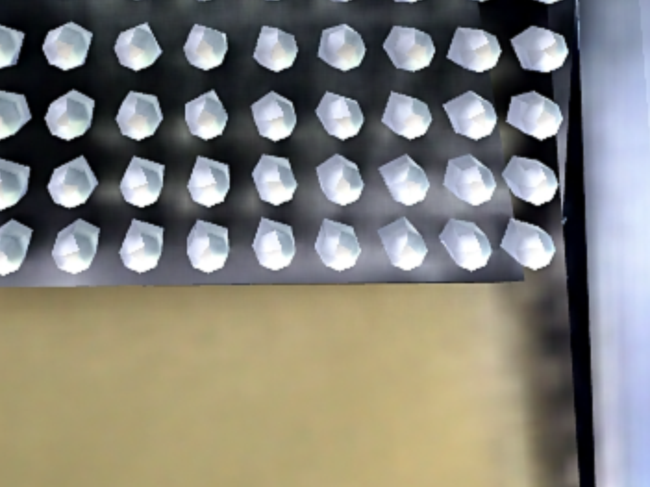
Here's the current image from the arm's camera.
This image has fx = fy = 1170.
Which is closer to the camera if you compare the point at <637, 456> and the point at <0, 189>?
the point at <0, 189>
Which is closer to the camera if you compare the point at <454, 454> and the point at <282, 108>?
the point at <282, 108>
how far is it the point at <282, 108> to the point at <637, 456>
Use centimeters.
7.2 cm
Estimate how far from the lens the point at <36, 191> is. Use centimeters.
13.0 cm
